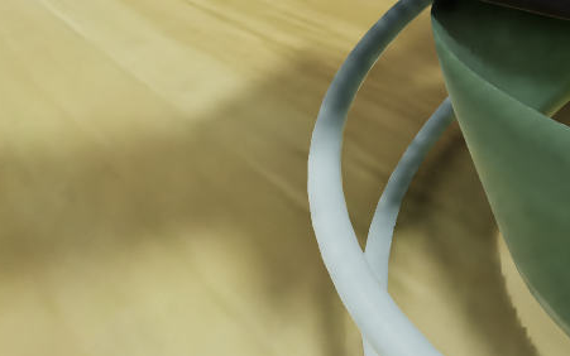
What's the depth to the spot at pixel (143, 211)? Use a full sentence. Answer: Along the camera's viewing axis, the spot at pixel (143, 211) is 187 mm out.
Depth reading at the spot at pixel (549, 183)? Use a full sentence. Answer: The estimated depth of the spot at pixel (549, 183) from the camera is 82 mm.
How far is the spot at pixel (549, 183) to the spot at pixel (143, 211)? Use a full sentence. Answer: The spot at pixel (143, 211) lies at a distance from the spot at pixel (549, 183) of about 129 mm.
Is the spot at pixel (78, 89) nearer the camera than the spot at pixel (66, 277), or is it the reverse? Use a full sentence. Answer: Weighing the spot at pixel (78, 89) against the spot at pixel (66, 277) for camera distance, the nearer is the spot at pixel (66, 277).
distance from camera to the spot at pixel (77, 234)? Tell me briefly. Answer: The spot at pixel (77, 234) sits 189 mm from the camera.
